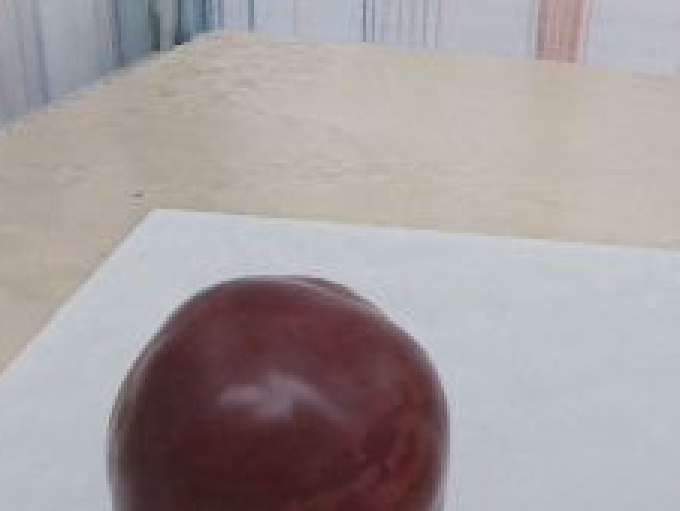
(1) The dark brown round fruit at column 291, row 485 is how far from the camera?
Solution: 20.2 centimeters
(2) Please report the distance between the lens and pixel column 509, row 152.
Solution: 55.7 centimeters
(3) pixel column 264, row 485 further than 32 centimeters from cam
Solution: no
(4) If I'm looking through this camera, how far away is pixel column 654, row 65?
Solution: 76.7 centimeters
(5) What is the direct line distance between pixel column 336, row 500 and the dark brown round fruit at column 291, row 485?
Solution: 0.9 centimeters
